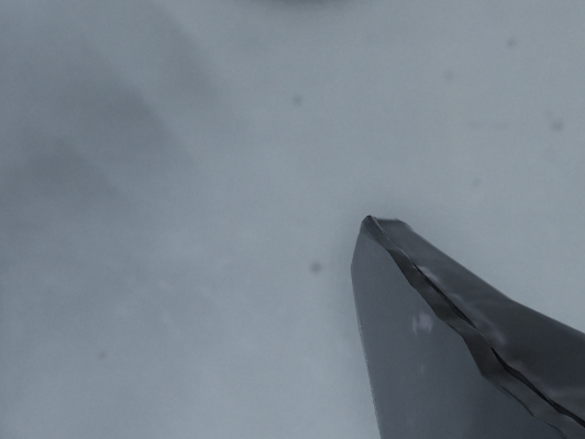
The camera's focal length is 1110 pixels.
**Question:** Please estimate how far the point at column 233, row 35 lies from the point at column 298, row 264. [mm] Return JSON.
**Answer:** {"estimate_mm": 38}

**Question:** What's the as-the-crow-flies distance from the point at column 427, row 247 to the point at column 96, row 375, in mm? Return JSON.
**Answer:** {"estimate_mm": 68}

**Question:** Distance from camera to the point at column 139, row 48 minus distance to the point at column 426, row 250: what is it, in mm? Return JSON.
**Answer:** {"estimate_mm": 41}

